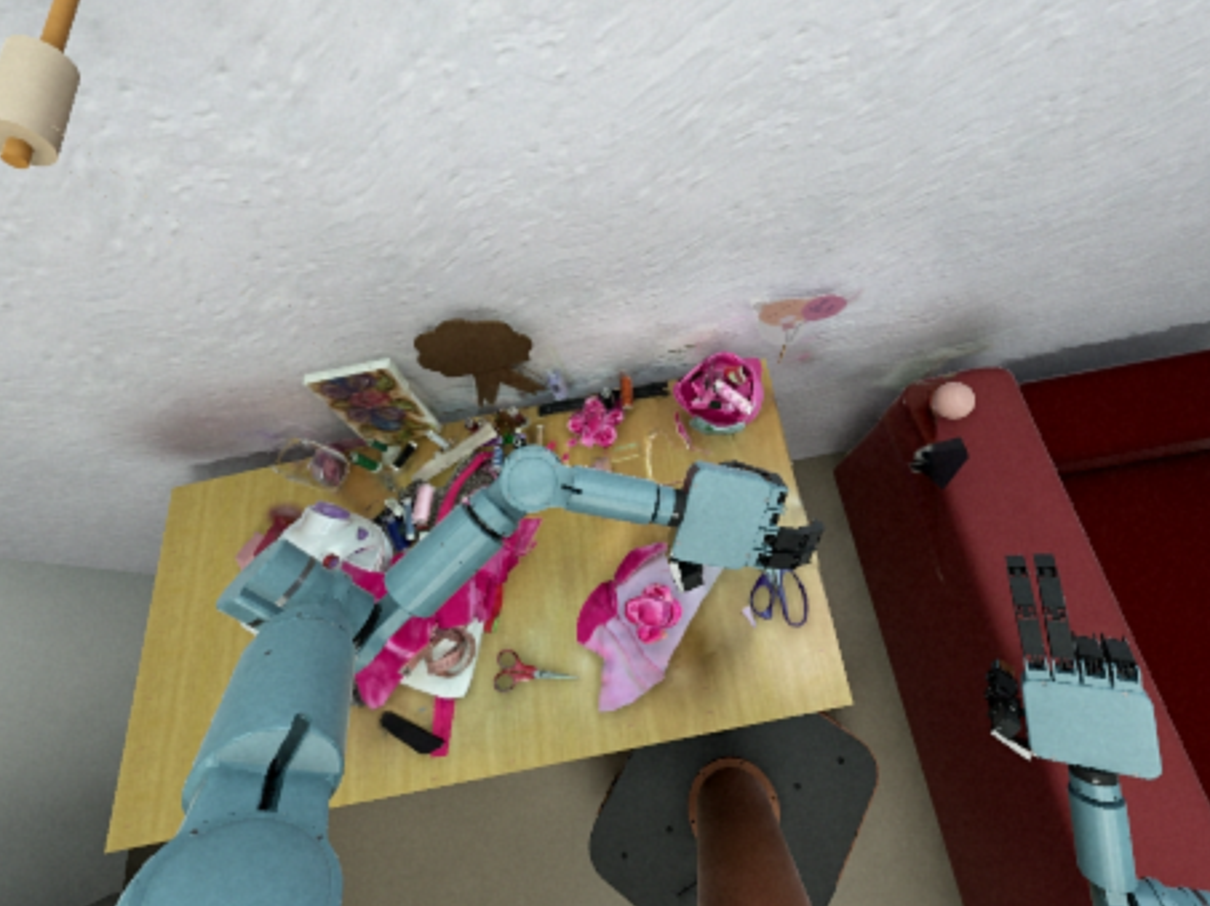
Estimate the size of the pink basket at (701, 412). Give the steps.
Physical size: about 13.3 cm
Opposite edges: (673, 394), (763, 394)
Apparent size = 763 - 673 = 90 px
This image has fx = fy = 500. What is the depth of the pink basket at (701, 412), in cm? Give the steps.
Distance from the camera = focal length * physical size / apparent size = 500 * 13.3 / 90 = 73.9 cm
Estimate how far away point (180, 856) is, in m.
0.239
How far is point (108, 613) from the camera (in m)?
1.462
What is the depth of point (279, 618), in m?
0.413
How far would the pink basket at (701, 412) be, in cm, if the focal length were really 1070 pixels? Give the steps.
Distance from the camera = focal length * physical size / apparent size = 1070 * 13.3 / 90 = 158.1 cm
